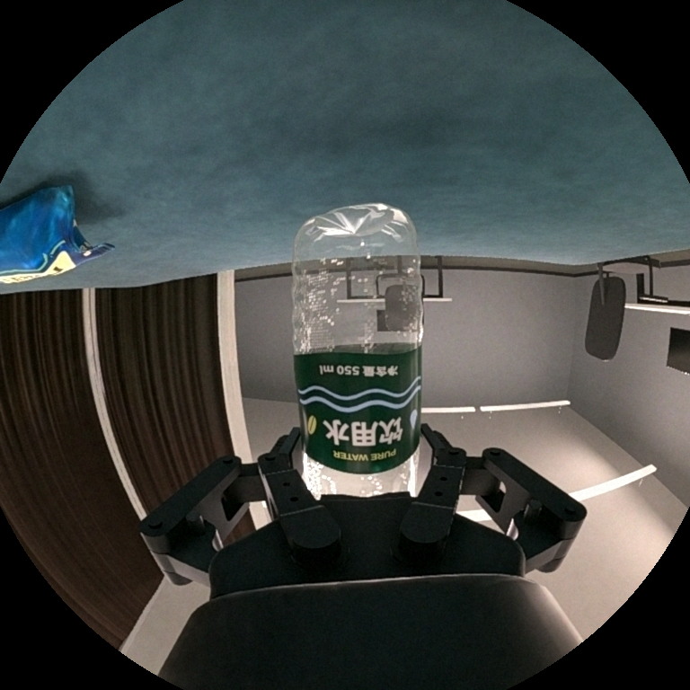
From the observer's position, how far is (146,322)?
42.1 centimetres

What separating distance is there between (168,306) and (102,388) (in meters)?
0.42

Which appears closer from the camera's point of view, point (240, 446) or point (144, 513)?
point (240, 446)

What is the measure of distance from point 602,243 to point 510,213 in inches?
4.63

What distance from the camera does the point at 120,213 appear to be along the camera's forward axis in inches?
3.50

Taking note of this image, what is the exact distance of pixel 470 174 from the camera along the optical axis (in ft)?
0.29

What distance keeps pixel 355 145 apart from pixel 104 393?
83.2 cm

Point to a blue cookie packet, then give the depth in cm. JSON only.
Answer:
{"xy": [67, 245], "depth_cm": 6.0}

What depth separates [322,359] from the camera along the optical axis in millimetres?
104

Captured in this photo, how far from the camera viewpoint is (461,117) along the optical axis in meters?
0.05

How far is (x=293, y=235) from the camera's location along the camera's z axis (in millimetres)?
194

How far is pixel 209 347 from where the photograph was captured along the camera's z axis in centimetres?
39.1

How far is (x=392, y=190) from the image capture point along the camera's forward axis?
4.45 inches

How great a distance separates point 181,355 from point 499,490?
19.06 inches

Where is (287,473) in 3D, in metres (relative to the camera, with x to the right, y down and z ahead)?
(-0.020, 0.045, 0.083)

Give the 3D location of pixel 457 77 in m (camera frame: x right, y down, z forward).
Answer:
(0.028, -0.065, 0.036)

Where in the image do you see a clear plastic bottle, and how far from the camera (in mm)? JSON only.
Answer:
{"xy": [375, 433], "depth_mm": 104}

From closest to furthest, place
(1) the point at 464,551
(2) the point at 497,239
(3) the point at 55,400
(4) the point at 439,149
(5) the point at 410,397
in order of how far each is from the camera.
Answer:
(1) the point at 464,551
(4) the point at 439,149
(5) the point at 410,397
(2) the point at 497,239
(3) the point at 55,400

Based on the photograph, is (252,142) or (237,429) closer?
(252,142)
